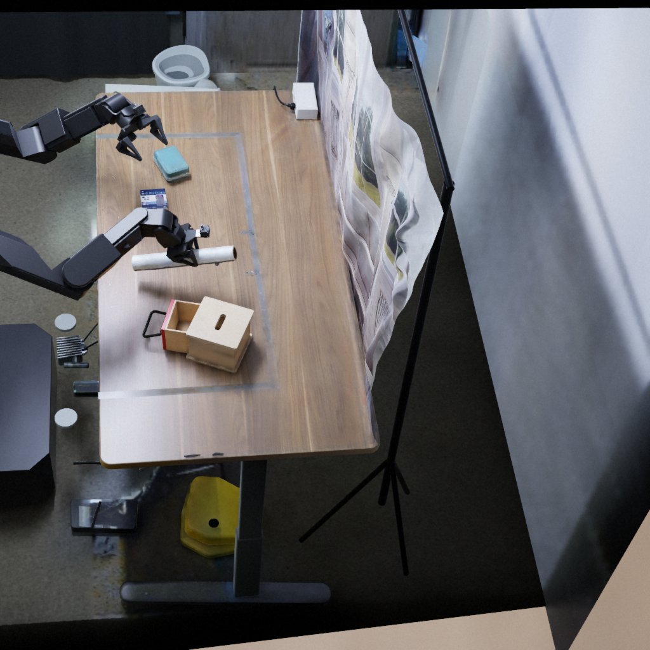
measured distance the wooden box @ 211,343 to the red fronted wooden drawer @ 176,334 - 0.11 meters.
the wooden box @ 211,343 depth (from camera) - 3.50 meters.
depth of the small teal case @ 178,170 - 4.01 meters.
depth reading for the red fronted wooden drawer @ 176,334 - 3.54 meters.
